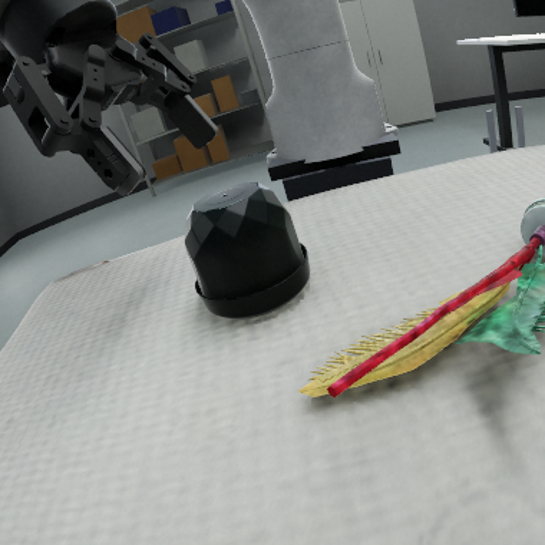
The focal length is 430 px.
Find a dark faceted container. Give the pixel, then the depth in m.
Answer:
[245, 241], 0.256 m

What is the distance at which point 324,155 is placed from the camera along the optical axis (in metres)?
0.53

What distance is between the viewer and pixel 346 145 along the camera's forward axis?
519 mm

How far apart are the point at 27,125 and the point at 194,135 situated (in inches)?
5.06

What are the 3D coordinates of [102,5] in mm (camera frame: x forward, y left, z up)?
(232, 112, 175)

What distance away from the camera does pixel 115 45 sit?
0.826 feet

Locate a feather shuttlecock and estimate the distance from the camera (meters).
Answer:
[430, 334], 0.201 meters

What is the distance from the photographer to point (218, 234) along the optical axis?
10.05 inches

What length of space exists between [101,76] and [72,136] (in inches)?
1.90

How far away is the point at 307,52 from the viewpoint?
1.562 feet

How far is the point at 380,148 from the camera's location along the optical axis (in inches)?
20.49

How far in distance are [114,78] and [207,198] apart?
4.05 inches

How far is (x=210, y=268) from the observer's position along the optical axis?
0.875 ft

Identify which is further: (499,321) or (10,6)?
(10,6)

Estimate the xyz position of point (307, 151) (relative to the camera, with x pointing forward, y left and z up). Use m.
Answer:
(0.533, -0.043, 0.153)

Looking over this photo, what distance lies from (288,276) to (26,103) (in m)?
0.19

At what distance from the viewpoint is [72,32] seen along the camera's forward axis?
23.2 centimetres

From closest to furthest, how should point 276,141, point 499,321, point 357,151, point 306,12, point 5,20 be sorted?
point 499,321, point 5,20, point 306,12, point 357,151, point 276,141
